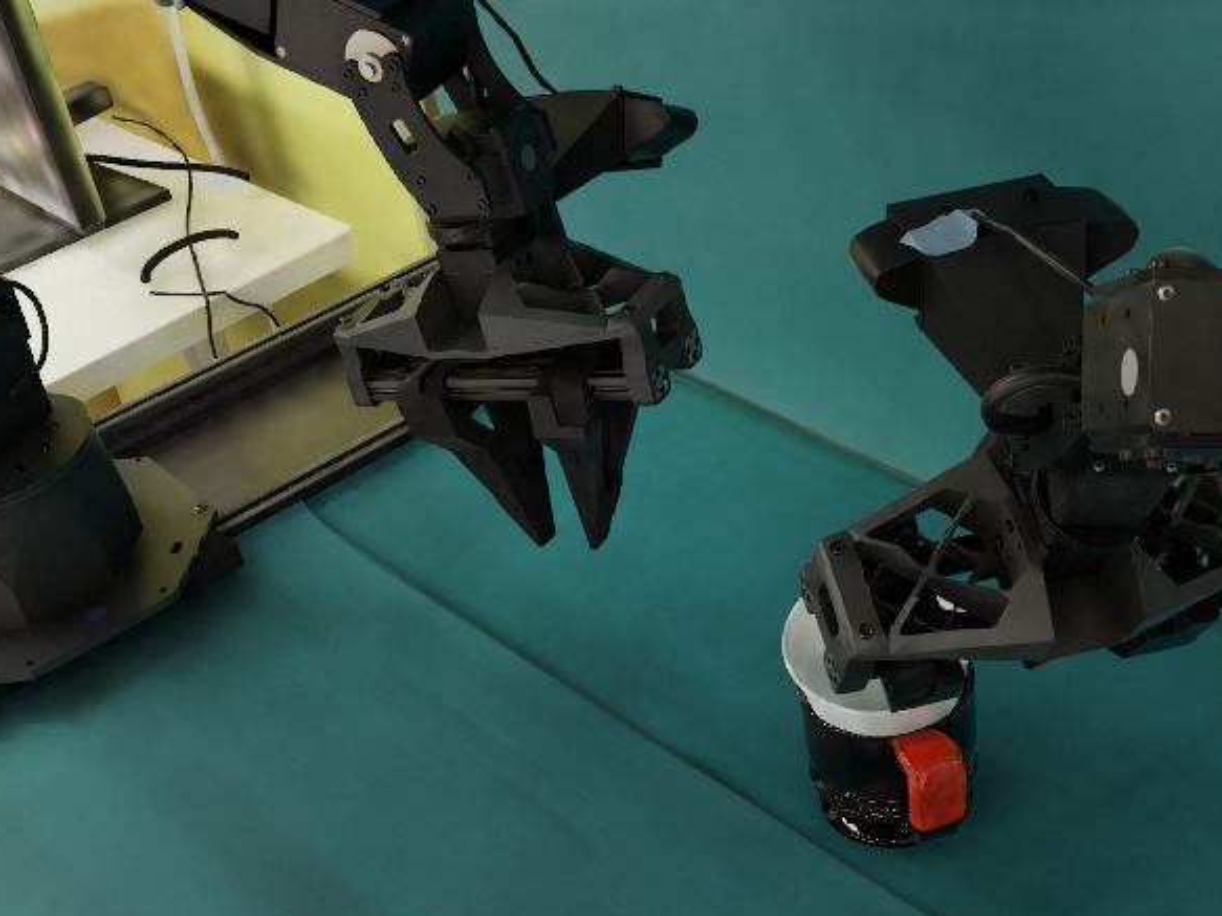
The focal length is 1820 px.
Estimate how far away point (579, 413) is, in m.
0.717
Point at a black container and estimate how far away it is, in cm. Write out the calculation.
Pixel: (877, 803)
Edges: (809, 773), (978, 748)
Size in the image = √((978 − 809)² + (773 − 748)²) = 171 px
True size ≈ 7.2 cm
Depth = focal length × true size / size in the image = 1820 × 7.2 / 171 = 76.6 cm
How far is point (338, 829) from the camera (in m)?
0.839
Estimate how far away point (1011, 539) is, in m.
0.580
